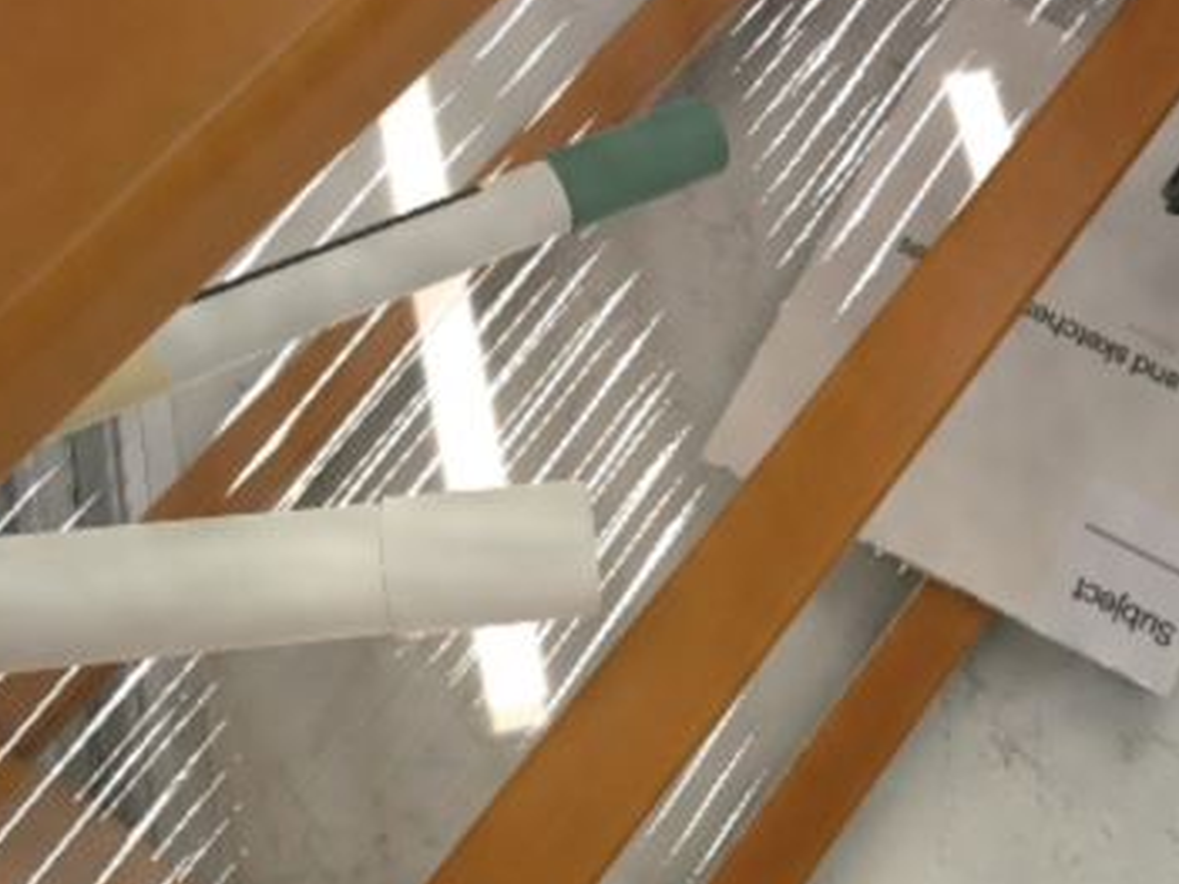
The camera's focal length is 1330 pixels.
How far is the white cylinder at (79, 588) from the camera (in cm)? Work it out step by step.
Physical span ≈ 1.9 cm
Endpoints: (73, 531), (87, 665)
Span in the image = sqrt((87 - 73)^2 + (665 - 531)^2) = 135 px
Distance = focal length * physical span / span in the image = 1330 * 1.9 / 135 = 18.7 cm
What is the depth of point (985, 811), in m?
0.371
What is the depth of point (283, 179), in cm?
8.0
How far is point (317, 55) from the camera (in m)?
0.075
